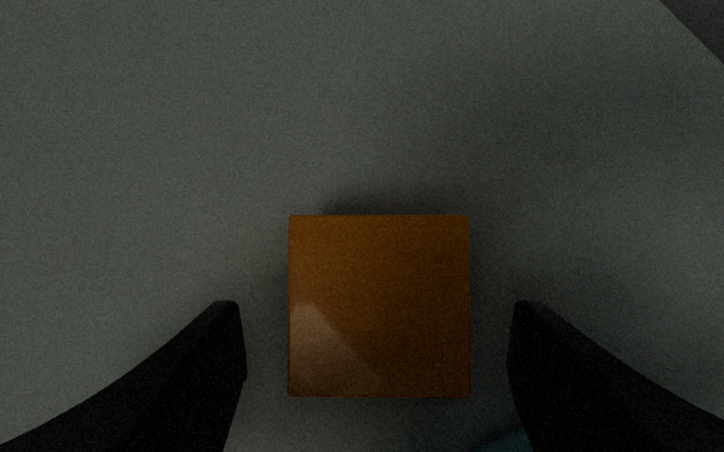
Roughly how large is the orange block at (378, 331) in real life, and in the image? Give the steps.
Real size ~ 3.9 cm
Opposite edges: (378, 214), (378, 397)
Size in pixels = 397 - 214 = 183 px
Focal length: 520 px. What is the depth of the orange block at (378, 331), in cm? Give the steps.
Depth = focal length * real size / size in pixels = 520 * 3.9 / 183 = 11.1 cm
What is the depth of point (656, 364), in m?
0.148
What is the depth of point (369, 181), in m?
0.152
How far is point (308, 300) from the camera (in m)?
0.112
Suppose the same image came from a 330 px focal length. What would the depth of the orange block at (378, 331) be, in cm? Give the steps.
Depth = focal length * real size / size in pixels = 330 * 3.9 / 183 = 7.0 cm
